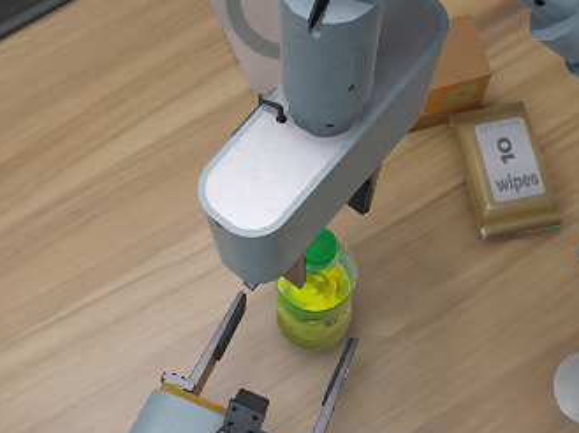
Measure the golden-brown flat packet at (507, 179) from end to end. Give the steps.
True span: about 12.6 cm
Opposite edges: (487, 107), (522, 232)
Apparent span = sqrt((522 - 487)^2 + (232 - 107)^2) = 130 px
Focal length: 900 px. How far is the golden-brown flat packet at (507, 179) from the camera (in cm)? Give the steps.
Depth = focal length * true span / apparent span = 900 * 12.6 / 130 = 87.2 cm
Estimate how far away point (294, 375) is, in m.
0.806
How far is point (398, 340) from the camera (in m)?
0.807
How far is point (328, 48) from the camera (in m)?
0.353
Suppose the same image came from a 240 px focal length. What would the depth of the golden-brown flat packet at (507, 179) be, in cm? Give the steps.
Depth = focal length * true span / apparent span = 240 * 12.6 / 130 = 23.3 cm
